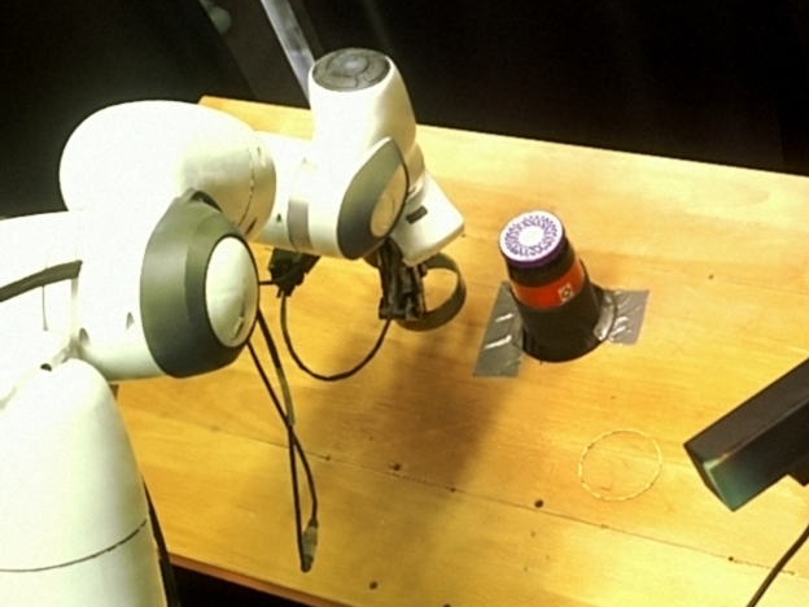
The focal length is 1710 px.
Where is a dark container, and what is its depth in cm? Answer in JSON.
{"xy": [547, 276], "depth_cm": 165.3}
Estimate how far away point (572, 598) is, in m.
1.537
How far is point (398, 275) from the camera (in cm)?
161.0
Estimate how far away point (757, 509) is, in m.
1.545
